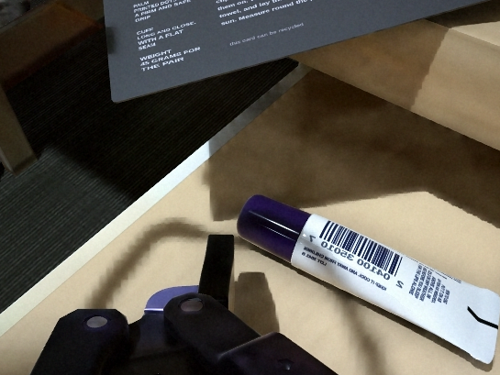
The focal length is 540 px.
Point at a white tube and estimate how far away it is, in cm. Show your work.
Pixel: (390, 278)
Endpoints: (301, 233), (497, 331)
Span in the image = √((497 - 301)² + (331 - 233)²) = 219 px
Physical span ≈ 6.3 cm
Distance = focal length × physical span / span in the image = 540 × 6.3 / 219 = 15.5 cm
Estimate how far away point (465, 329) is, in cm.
15.3
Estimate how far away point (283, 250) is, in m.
0.168
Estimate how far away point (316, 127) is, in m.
0.219
